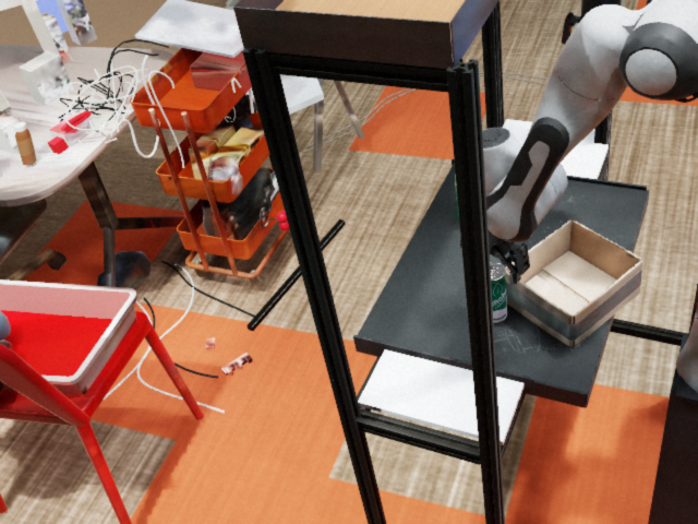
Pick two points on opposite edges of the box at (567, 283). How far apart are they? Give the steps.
Physical size: about 24.4 cm
Edges: (526, 318), (617, 243)
Size in pixels = sqrt((617 - 526)^2 + (318 - 243)^2) = 118 px
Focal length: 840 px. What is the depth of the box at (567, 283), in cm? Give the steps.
Distance = focal length * physical size / size in pixels = 840 * 24.4 / 118 = 173.7 cm
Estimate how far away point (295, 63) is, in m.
1.122
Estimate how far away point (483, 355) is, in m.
1.337
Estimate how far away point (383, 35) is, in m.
1.021
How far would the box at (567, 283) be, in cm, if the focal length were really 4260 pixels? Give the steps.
Distance = focal length * physical size / size in pixels = 4260 * 24.4 / 118 = 880.9 cm
